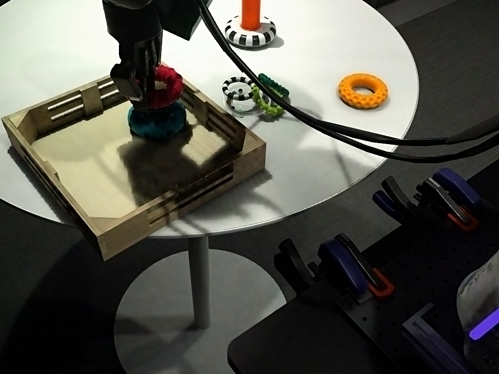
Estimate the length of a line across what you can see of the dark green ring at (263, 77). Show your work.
Actual size ≈ 6.3 cm
Edges: (258, 74), (288, 95)
Apparent size = √((288 − 258)² + (95 − 74)²) = 37 px
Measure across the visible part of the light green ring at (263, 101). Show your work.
Actual size ≈ 6.3 cm
Edges: (251, 91), (279, 114)
Apparent size = √((279 − 251)² + (114 − 91)²) = 36 px
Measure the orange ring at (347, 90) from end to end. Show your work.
Actual size ≈ 8.7 cm
Edges: (338, 90), (387, 90)
Apparent size = 387 − 338 = 49 px
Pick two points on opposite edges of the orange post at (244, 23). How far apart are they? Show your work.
Actual size ≈ 9.6 cm
Edges: (226, 23), (273, 23)
Apparent size = 273 − 226 = 47 px
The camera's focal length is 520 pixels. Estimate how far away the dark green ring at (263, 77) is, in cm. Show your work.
Depth = focal length × actual size ÷ apparent size = 520 × 6.3 ÷ 37 = 88.5 cm
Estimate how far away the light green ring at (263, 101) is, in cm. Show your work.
Depth = focal length × actual size ÷ apparent size = 520 × 6.3 ÷ 36 = 91.0 cm
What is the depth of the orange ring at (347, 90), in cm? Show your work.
Depth = focal length × actual size ÷ apparent size = 520 × 8.7 ÷ 49 = 92.3 cm
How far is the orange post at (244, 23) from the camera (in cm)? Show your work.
Depth = focal length × actual size ÷ apparent size = 520 × 9.6 ÷ 47 = 106.2 cm
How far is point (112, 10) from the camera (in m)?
0.655
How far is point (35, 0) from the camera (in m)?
1.165
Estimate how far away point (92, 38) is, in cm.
106.0
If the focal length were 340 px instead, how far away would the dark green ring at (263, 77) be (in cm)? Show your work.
Depth = focal length × actual size ÷ apparent size = 340 × 6.3 ÷ 37 = 57.9 cm
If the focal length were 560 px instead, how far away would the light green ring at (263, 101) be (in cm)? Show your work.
Depth = focal length × actual size ÷ apparent size = 560 × 6.3 ÷ 36 = 98.0 cm
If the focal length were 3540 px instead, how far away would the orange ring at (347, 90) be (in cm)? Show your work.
Depth = focal length × actual size ÷ apparent size = 3540 × 8.7 ÷ 49 = 628.5 cm
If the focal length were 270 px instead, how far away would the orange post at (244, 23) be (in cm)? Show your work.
Depth = focal length × actual size ÷ apparent size = 270 × 9.6 ÷ 47 = 55.1 cm
